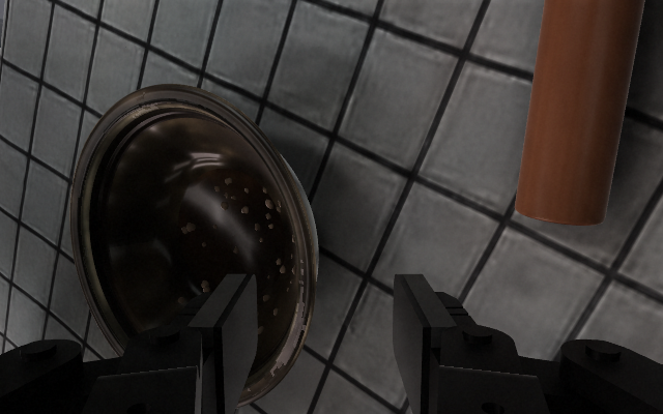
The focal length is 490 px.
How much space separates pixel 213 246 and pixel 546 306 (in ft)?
0.49

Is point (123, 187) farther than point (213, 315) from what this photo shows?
Yes

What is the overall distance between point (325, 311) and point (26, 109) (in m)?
0.23

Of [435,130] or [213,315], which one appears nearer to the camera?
[213,315]

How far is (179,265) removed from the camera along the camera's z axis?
0.24 m

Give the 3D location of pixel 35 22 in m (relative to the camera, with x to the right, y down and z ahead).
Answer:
(-0.170, -0.106, 0.284)

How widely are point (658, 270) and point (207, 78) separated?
196 millimetres

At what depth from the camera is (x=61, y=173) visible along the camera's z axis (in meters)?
0.29

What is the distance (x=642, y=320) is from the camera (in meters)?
0.16

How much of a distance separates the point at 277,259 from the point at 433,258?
0.07 meters

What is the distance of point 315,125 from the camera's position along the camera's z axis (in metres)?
0.21

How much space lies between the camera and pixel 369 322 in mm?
208

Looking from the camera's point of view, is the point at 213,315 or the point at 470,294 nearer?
the point at 213,315

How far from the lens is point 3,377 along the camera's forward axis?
7.1 cm

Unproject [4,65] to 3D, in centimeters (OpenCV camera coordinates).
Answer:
(-20.0, -8.6, 30.2)

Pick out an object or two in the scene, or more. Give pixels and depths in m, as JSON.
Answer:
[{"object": "reddish-brown rod", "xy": [574, 100], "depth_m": 0.137}]

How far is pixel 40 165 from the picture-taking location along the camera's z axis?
302mm

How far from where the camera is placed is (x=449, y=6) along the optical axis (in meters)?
0.17
